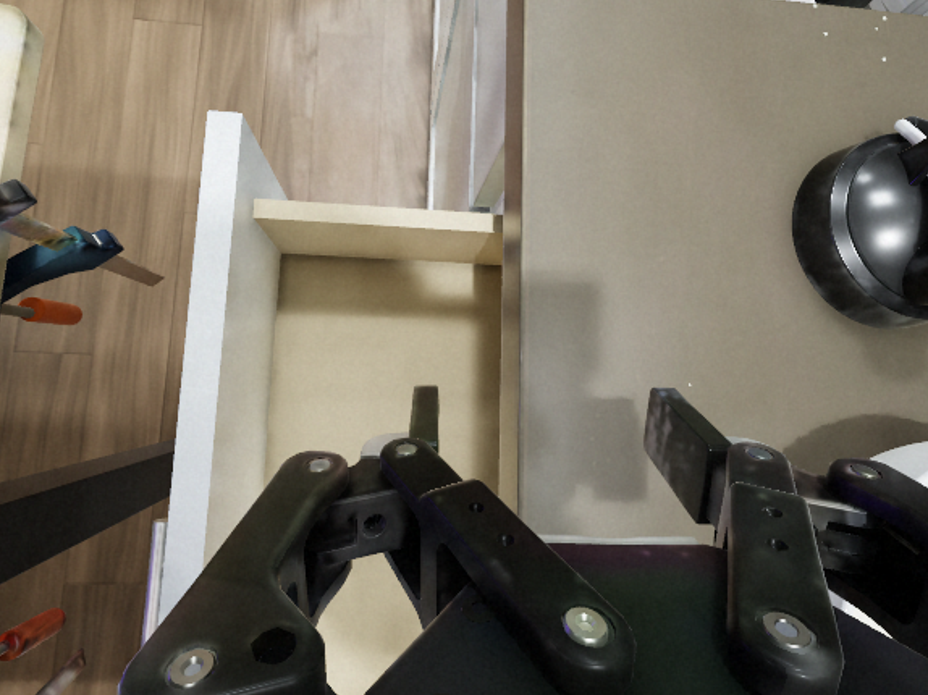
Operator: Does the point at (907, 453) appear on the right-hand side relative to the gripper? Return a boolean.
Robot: true
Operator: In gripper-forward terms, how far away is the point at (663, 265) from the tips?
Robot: about 10.1 centimetres
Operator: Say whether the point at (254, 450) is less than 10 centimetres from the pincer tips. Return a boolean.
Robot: false
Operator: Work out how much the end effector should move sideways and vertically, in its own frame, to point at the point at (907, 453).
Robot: 14.9 centimetres to the right and 3.2 centimetres down
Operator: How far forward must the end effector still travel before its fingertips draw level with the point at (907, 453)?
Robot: about 2.8 centimetres
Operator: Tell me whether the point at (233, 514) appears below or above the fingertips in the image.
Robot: below
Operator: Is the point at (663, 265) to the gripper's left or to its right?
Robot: right
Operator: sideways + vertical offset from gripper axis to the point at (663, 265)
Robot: 7.7 centimetres to the right and 2.8 centimetres up
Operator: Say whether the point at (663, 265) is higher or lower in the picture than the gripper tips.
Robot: higher
